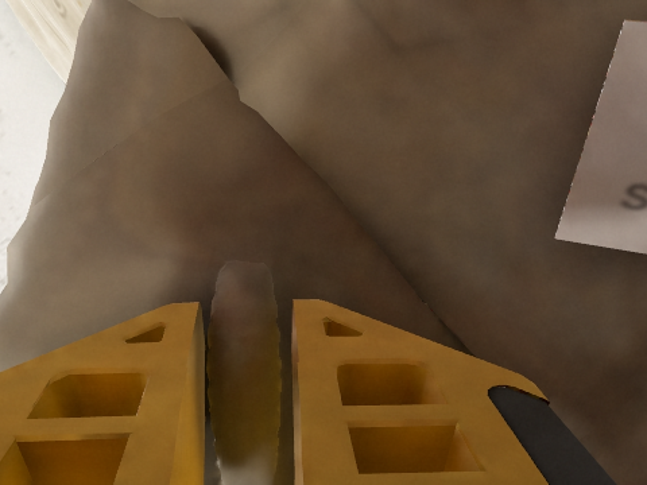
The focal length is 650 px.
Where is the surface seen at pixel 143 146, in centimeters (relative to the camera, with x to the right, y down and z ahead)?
(-3.5, -1.9, 12.2)

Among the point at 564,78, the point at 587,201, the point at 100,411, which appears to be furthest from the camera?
the point at 564,78

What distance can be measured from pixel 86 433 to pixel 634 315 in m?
0.10

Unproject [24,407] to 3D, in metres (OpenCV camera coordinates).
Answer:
(-0.030, 0.017, 0.064)

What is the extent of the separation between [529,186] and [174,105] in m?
0.07

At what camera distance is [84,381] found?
72 millimetres

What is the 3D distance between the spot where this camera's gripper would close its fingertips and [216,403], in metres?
0.01

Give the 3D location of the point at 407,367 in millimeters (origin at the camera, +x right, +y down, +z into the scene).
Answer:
(10, 14, 76)

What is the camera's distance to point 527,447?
0.06m

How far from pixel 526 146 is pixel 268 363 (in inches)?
2.69

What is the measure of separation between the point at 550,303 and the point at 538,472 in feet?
0.24

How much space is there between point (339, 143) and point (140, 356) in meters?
0.07

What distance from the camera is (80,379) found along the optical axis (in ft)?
0.23

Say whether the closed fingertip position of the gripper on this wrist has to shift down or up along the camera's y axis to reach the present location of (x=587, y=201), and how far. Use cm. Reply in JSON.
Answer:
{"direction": "up", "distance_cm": 1.8}

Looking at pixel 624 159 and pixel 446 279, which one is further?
pixel 446 279

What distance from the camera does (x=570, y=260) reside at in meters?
0.12

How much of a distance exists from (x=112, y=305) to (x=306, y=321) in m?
0.04

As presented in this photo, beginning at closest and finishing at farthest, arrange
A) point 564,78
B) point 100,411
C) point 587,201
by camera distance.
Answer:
point 100,411, point 587,201, point 564,78

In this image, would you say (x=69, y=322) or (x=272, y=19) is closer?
(x=69, y=322)

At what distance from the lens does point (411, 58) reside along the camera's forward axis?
0.13 metres

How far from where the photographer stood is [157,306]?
0.10 meters

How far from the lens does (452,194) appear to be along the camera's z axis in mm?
126

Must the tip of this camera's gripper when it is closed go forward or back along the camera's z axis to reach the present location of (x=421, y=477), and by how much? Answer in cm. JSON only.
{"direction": "back", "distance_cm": 4.2}

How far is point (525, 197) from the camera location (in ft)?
0.41

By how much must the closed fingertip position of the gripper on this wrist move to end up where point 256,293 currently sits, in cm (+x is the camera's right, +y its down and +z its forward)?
(0.2, -0.5, -0.6)

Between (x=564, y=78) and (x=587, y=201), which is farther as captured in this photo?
(x=564, y=78)

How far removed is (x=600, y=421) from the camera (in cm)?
12.6
